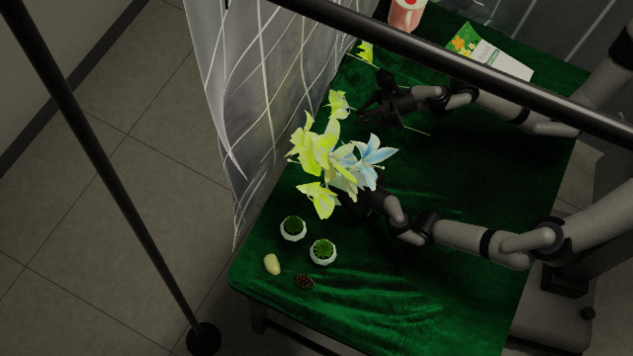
I want to know how far the blue lily at pixel (367, 156) is from the camera.
A. 0.74 m
B. 1.43 m
B
Could you estimate how far the yellow lily at pixel (296, 136) is from the camera?
A. 1.35 m
B. 2.71 m
A
What depth would a depth sensor at the camera report for the surface at (185, 279)?
A. 2.28 m
B. 1.48 m
C. 0.96 m
A
Does the potted succulent at pixel (290, 232) lie beyond 1 m of the camera?
A. No
B. Yes
B
the depth at the surface at (298, 144)?
A. 1.33 m
B. 2.39 m
A
